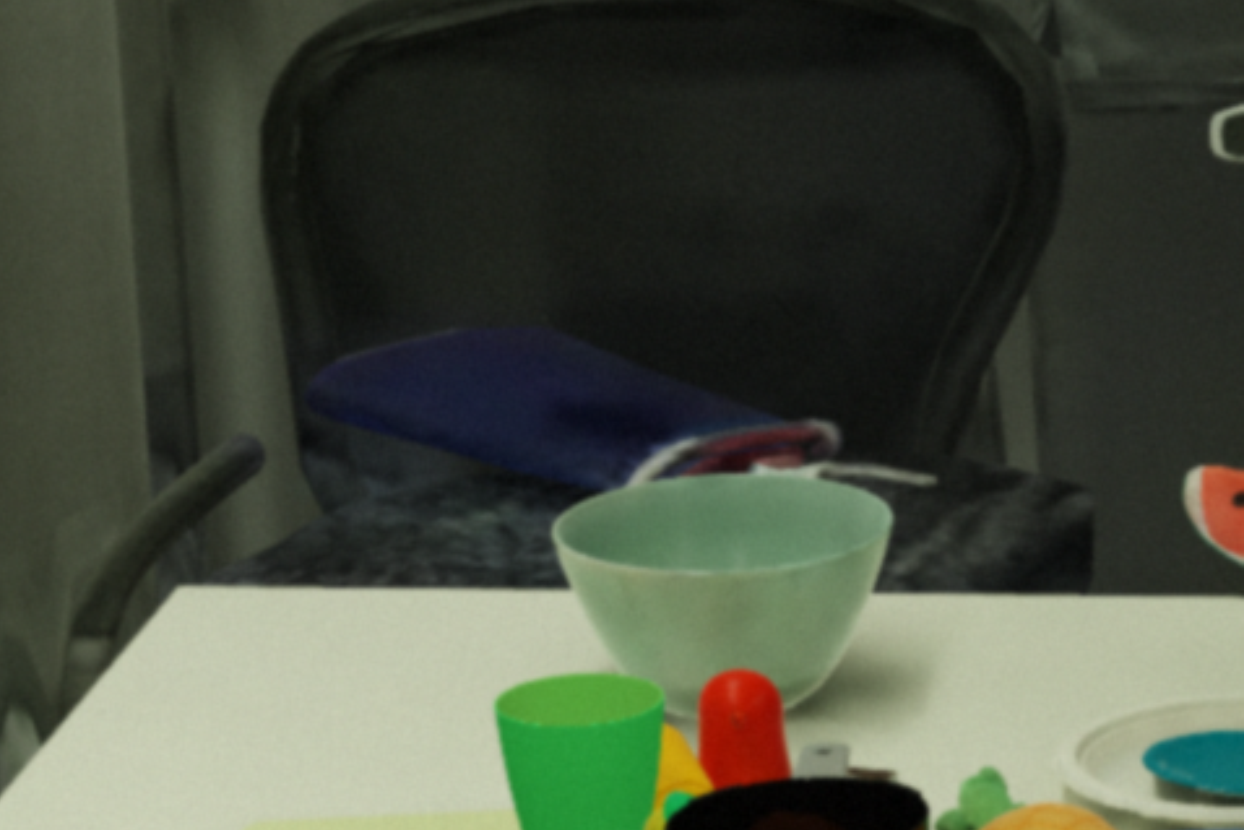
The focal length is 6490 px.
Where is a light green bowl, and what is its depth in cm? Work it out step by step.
Pixel: (730, 578)
Endpoints: (580, 606), (874, 580)
Size in the image = sqrt((874 - 580)**2 + (606 - 580)**2) = 295 px
Physical size ~ 14.2 cm
Depth = focal length * physical size / size in the image = 6490 * 14.2 / 295 = 312.4 cm
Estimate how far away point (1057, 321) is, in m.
4.643
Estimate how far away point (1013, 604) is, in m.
3.292
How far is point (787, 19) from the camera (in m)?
4.018
